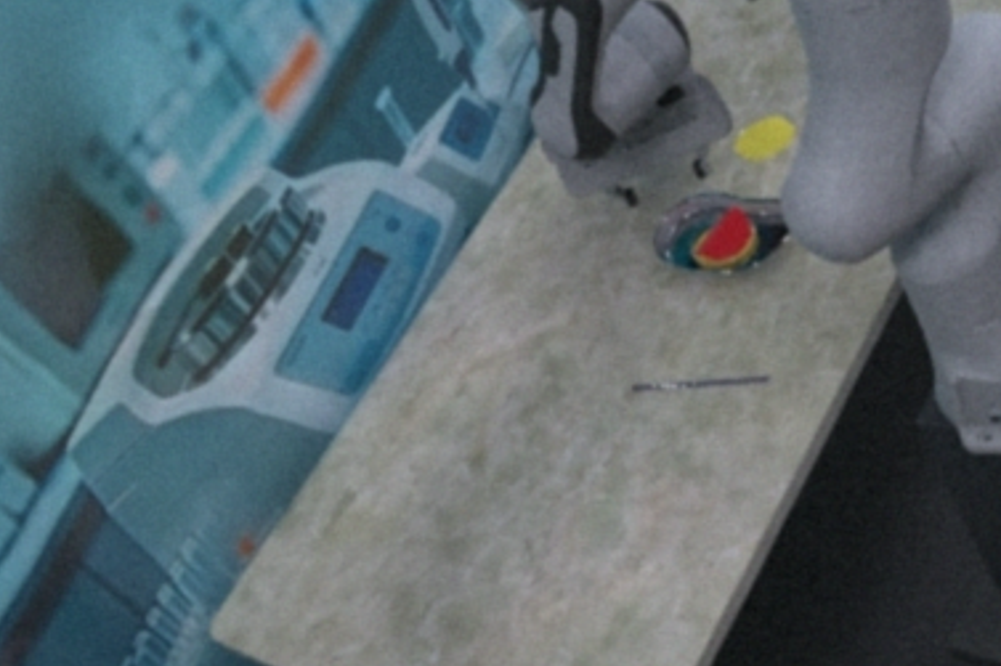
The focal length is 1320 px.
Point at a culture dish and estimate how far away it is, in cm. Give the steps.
Position in the image: (776, 128)
Edge pixels: (732, 150), (794, 119)
Apparent span = √((794 - 732)² + (150 - 119)²) = 69 px
True span ≈ 8.8 cm
Distance from the camera = focal length · true span / apparent span = 1320 · 8.8 / 69 = 168.3 cm
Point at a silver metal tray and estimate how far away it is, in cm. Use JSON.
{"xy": [763, 218], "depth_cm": 166.5}
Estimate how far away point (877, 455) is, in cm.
224.6
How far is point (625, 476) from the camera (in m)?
1.523
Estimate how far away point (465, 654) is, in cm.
148.4
